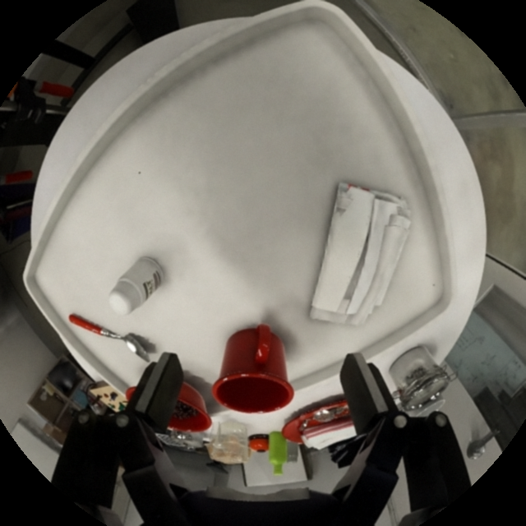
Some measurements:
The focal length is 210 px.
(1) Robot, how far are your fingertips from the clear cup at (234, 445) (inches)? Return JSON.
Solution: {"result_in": 15.8}
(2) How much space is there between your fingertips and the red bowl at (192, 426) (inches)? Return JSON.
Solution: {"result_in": 14.5}
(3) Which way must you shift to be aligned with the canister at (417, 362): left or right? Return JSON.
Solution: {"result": "right"}
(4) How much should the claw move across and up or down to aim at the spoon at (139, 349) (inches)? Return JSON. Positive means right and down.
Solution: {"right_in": -7.8, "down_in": 5.9}
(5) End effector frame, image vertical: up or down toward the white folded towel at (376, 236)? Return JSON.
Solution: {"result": "up"}
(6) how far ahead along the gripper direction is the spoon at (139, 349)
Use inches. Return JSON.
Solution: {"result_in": 4.9}
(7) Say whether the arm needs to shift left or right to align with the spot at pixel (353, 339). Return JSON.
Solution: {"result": "right"}
